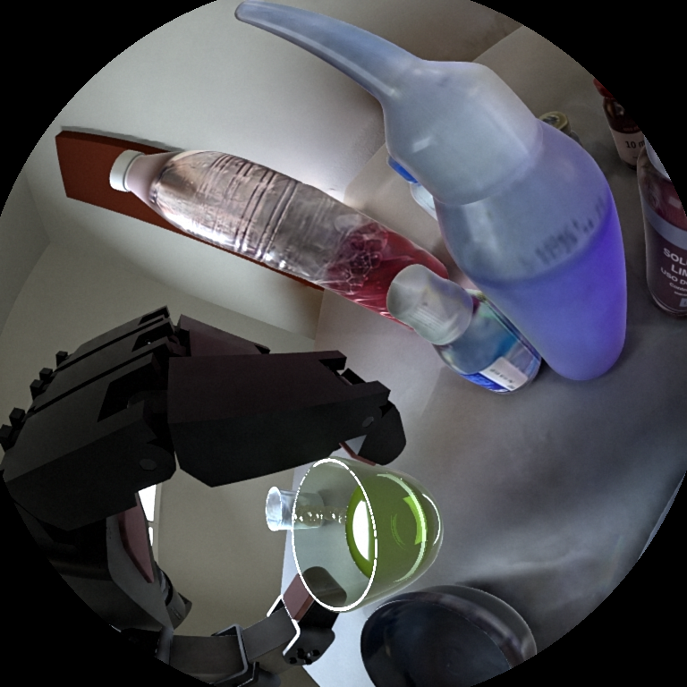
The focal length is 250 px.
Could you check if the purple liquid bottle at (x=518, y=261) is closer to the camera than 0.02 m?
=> no
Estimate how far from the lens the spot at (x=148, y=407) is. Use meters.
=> 0.038 m
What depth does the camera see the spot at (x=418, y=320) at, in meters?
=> 0.078 m
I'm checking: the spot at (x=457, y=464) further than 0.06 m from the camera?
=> yes
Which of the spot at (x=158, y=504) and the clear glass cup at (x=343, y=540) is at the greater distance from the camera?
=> the spot at (x=158, y=504)
